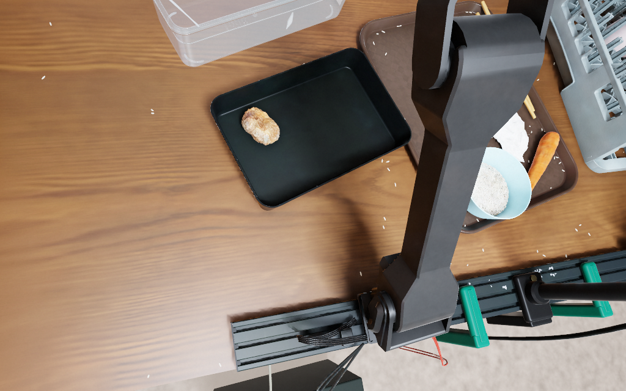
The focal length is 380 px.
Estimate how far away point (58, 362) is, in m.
0.452
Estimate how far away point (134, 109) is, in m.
0.556
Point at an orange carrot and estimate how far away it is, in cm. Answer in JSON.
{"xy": [548, 140], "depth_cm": 66.5}
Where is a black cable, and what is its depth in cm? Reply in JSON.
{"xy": [589, 332], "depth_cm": 52.3}
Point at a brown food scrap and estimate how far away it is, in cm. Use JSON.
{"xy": [259, 132], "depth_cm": 56.0}
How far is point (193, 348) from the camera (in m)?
0.487
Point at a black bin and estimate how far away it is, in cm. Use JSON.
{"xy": [330, 99], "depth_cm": 62.6}
